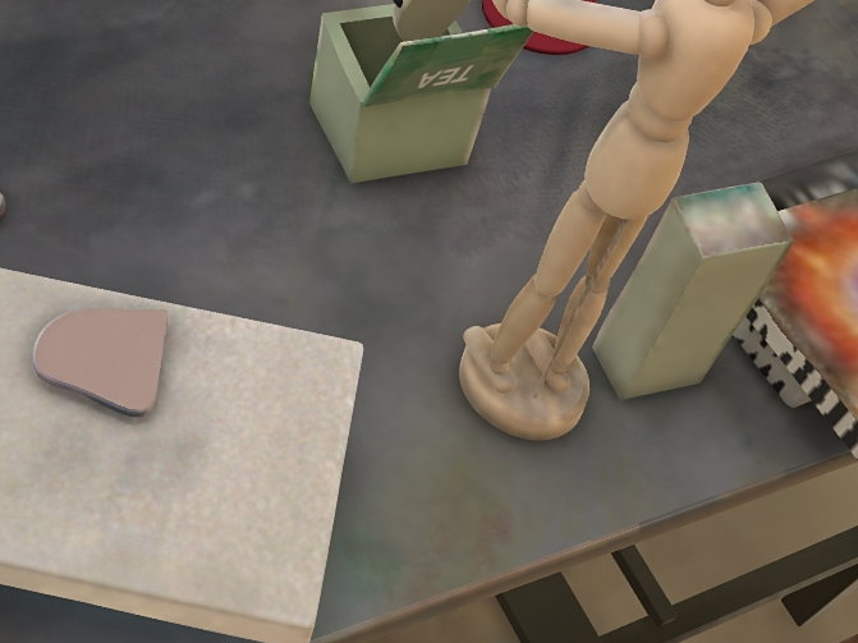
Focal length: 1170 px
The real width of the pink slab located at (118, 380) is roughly 5.7 cm.
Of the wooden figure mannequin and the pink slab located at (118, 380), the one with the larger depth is the wooden figure mannequin.
